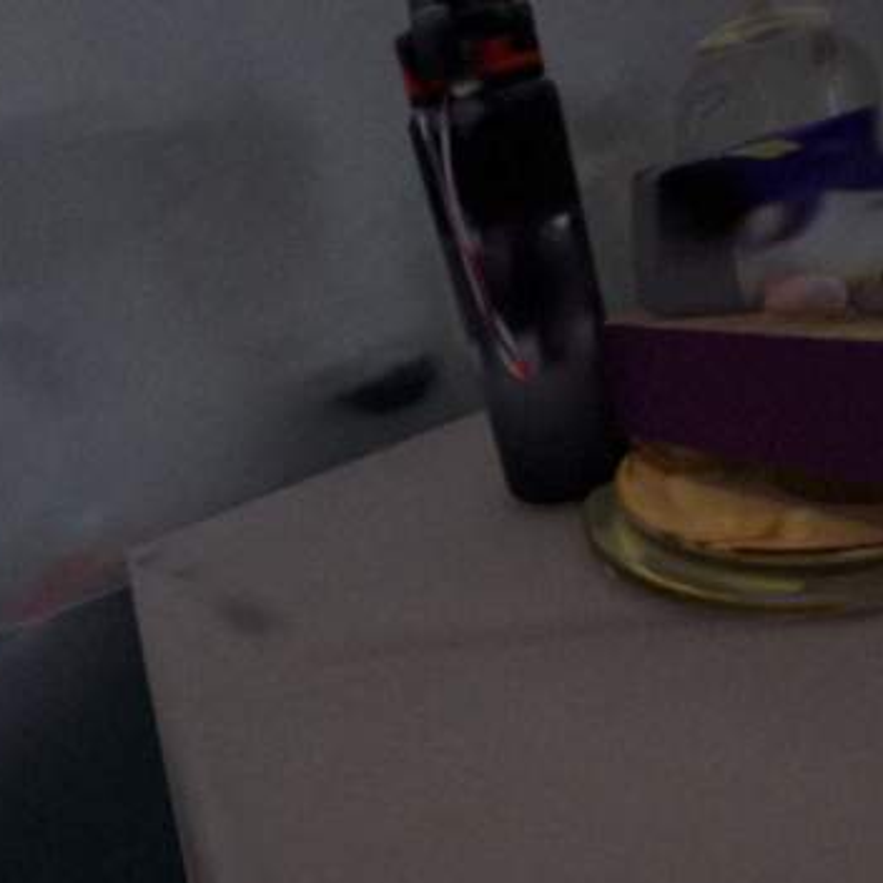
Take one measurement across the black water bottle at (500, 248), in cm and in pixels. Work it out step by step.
Physical size ~ 8.0 cm
Endpoints: (444, 261), (588, 230)
Size in the image = sqrt((588 - 444)**2 + (261 - 230)**2) = 147 px
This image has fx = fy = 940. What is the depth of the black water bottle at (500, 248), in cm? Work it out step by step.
Distance from the camera = focal length * physical size / size in the image = 940 * 8.0 / 147 = 51.2 cm
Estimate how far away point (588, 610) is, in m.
0.443
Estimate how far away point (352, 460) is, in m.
0.742
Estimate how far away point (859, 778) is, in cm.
30.8
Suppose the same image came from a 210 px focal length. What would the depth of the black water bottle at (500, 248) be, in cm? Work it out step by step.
Distance from the camera = focal length * physical size / size in the image = 210 * 8.0 / 147 = 11.4 cm
